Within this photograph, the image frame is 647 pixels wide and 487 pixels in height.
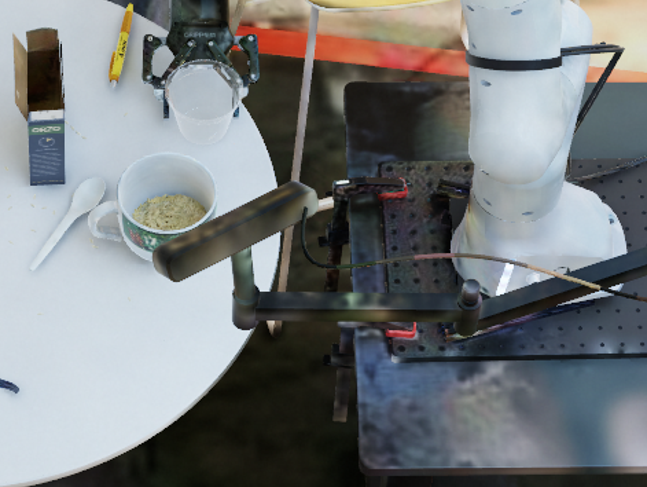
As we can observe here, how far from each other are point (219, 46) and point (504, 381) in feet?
1.80

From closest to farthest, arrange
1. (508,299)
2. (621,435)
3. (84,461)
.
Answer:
(508,299) < (84,461) < (621,435)

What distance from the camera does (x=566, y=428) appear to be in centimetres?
344.5

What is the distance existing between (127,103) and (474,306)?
81.2cm

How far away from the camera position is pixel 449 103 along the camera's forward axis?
146.88 inches

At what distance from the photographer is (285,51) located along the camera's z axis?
4906 millimetres

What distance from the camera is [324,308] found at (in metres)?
2.82

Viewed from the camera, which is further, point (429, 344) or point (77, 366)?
point (429, 344)

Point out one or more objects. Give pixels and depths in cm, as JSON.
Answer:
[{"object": "dark blue open carton", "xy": [40, 90], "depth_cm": 343.5}, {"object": "clear cup", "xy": [210, 110], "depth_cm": 349.3}, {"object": "white spoon", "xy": [87, 202], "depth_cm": 339.9}]

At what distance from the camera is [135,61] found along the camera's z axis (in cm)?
353.4

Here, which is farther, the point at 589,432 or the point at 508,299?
the point at 589,432

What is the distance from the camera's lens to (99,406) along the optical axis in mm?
3237

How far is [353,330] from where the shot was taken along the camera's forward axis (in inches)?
138.28

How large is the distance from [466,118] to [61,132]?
0.63 m

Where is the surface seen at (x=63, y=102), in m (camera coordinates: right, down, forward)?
(-0.309, -0.167, 3.321)

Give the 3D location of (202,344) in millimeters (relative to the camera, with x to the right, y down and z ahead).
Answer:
(-142, 119, 3293)

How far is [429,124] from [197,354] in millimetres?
589

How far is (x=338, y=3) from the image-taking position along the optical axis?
3965 millimetres
